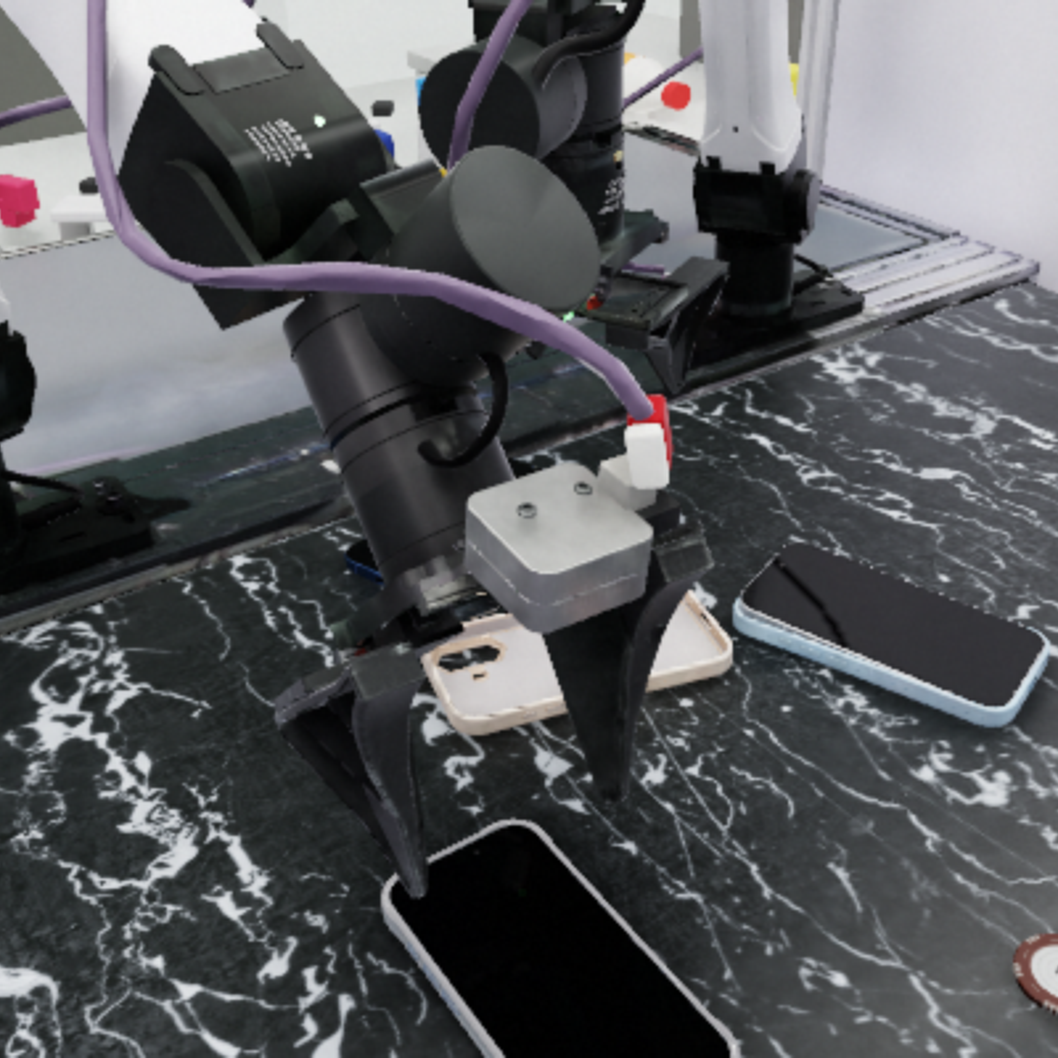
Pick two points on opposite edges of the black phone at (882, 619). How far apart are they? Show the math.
Physical span ≈ 14.5 cm
Edges: (759, 573), (1028, 675)
Span in the image = √((1028 − 759)² + (675 − 573)²) = 288 px
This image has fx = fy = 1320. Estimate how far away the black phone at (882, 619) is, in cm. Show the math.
Distance = focal length × physical span / span in the image = 1320 × 14.5 / 288 = 66.5 cm
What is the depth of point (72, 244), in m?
1.249
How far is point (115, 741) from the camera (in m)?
0.636
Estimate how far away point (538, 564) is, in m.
0.356
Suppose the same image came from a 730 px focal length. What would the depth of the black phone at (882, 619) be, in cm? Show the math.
Distance = focal length × physical span / span in the image = 730 × 14.5 / 288 = 36.8 cm
